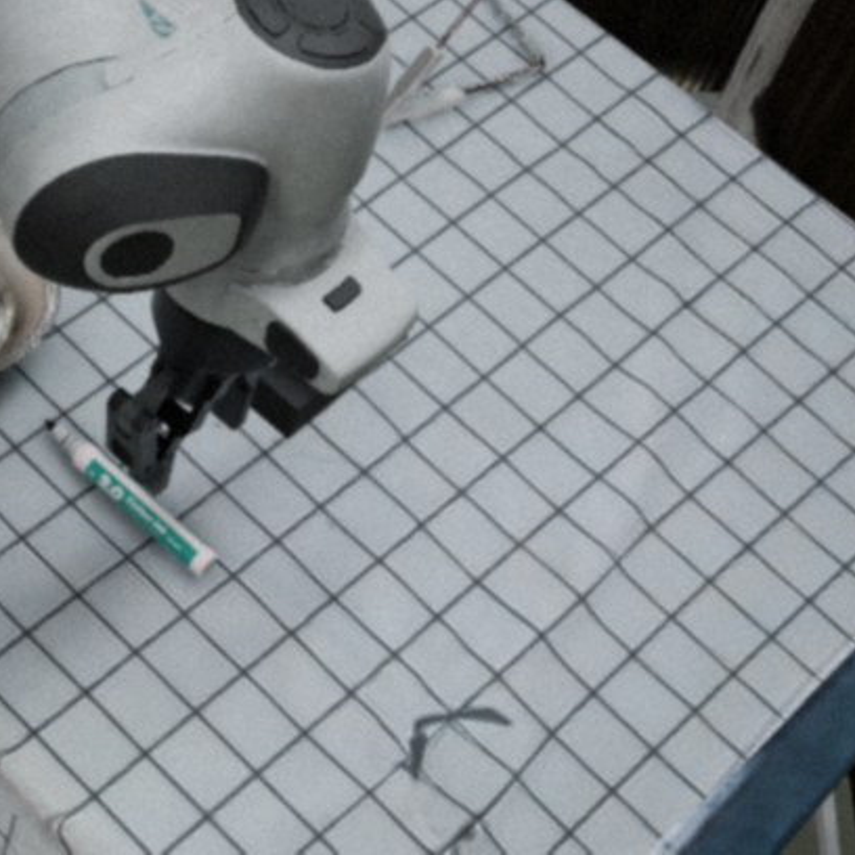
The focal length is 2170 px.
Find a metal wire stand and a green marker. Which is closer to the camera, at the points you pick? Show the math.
Metal wire stand: at (415, 72), depth ≈ 143.7 cm
Green marker: at (126, 495), depth ≈ 125.0 cm
Depths: 125.0 < 143.7
Closer to the camera: green marker
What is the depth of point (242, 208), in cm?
91.6
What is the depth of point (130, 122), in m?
0.89
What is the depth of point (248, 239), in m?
0.95
